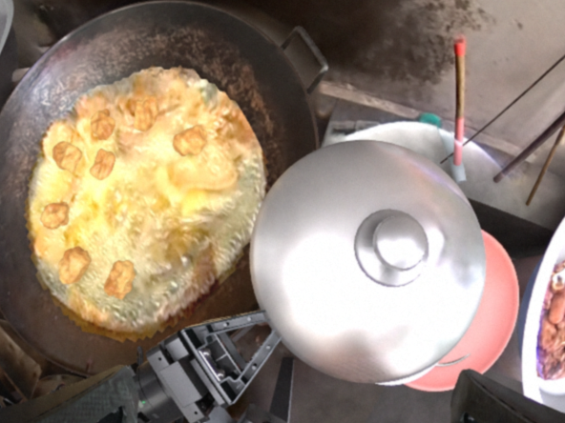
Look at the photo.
how much behind point [177, 298] is the long cylindrical stick at pixel [460, 176]
(A) 30 cm (B) 51 cm
Answer:
A
Camera-wise, point [438, 403] or point [378, 274], which is closer?
(A) point [378, 274] (B) point [438, 403]
Answer:
A
Am I right that point [127, 384] is closer to the camera than point [233, 393], or not?
(A) No (B) Yes
Answer:
B
I'd like the distance from the camera to the steel pot lid at pixel [398, 259].
(A) 21 cm (B) 45 cm
Answer:
A
depth from camera for point [145, 311]
(A) 48 cm (B) 87 cm
Answer:
A
